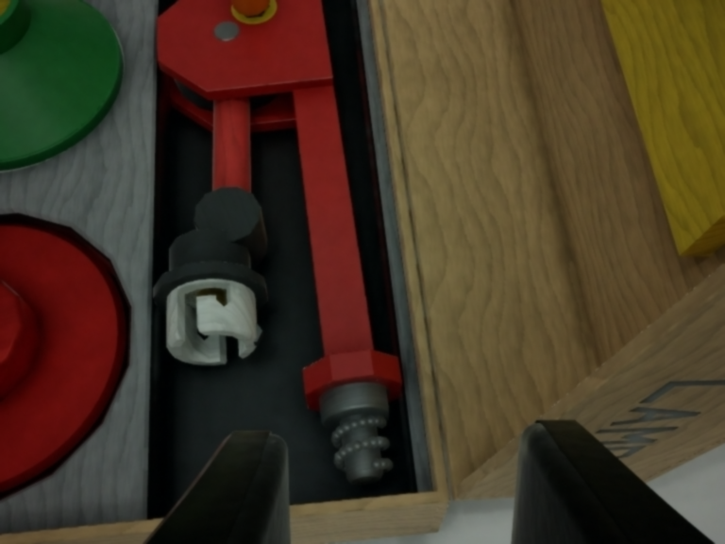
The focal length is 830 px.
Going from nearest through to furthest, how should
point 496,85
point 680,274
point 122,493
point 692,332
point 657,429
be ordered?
point 692,332, point 657,429, point 680,274, point 122,493, point 496,85

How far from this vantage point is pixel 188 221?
282 millimetres

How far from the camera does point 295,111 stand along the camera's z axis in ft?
0.90

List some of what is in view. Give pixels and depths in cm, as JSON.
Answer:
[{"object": "lamp stem", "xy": [199, 40], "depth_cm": 28.6}]

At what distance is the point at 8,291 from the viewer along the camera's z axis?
9.37 inches

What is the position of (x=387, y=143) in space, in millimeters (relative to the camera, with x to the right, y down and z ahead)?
(8, -42, 270)

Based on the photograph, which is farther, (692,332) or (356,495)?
(356,495)

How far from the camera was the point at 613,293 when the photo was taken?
0.22 meters

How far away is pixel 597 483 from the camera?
7.3cm

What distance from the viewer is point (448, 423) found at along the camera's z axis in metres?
0.22

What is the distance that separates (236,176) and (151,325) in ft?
0.18

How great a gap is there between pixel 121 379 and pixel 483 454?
0.11 m

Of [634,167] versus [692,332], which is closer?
[692,332]

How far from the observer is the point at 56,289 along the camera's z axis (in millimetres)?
253

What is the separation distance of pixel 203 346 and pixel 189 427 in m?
0.03

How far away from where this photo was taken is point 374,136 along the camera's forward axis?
275mm

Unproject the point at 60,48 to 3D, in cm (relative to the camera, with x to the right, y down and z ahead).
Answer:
(-9.7, -7.2, 26.8)

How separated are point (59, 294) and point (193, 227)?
0.05 m
